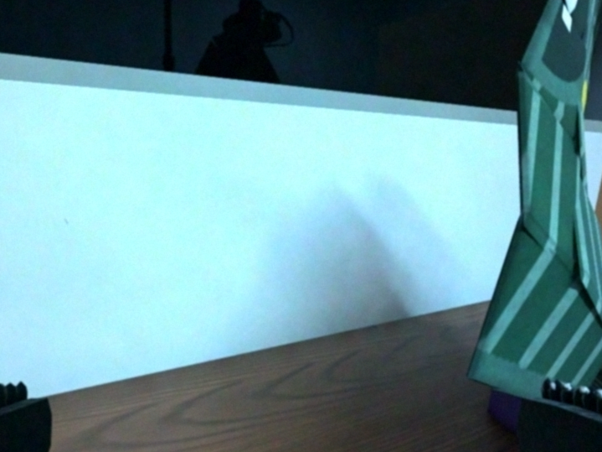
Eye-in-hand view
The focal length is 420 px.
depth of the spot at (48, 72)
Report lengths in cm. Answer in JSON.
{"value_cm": 45.2}

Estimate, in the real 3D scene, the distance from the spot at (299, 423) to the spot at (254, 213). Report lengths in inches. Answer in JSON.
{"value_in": 10.6}

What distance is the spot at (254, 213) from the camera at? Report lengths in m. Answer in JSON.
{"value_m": 0.584}

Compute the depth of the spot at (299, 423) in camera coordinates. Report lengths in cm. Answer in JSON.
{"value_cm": 48.6}

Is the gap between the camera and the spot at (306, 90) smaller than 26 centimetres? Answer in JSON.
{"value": false}

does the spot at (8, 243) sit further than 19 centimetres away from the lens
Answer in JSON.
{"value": true}

